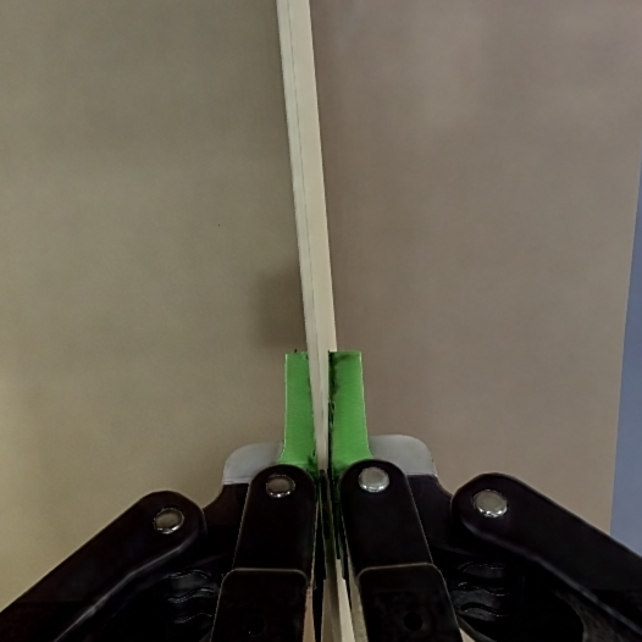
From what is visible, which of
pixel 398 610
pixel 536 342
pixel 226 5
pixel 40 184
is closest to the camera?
pixel 398 610

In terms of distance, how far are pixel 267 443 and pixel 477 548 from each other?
4.5 centimetres

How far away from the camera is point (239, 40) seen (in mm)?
210

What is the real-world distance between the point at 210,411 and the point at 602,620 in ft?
0.56

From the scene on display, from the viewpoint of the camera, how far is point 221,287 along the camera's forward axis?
0.782 ft

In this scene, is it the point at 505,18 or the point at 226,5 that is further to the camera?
the point at 505,18

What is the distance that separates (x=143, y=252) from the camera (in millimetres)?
235

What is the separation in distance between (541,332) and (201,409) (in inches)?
5.28

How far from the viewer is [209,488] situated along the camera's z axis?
26.6 cm

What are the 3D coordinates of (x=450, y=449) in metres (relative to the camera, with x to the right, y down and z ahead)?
(0.053, 0.052, 0.298)

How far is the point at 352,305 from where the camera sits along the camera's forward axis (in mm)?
276

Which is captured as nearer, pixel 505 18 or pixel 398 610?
pixel 398 610

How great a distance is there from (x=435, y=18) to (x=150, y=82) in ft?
0.33

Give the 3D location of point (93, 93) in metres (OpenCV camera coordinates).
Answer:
(-0.073, -0.073, 0.216)

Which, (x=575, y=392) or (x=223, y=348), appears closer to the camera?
(x=223, y=348)

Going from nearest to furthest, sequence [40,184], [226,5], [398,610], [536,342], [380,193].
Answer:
[398,610]
[226,5]
[40,184]
[380,193]
[536,342]

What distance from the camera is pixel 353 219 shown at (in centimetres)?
26.5

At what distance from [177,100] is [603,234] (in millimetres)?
163

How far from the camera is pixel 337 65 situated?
24.6 centimetres

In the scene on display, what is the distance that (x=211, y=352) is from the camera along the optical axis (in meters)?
0.25

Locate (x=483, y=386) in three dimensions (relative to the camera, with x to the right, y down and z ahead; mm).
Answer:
(65, 26, 288)

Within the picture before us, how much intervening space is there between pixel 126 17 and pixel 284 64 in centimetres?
13.0

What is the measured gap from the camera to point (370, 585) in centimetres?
9.9
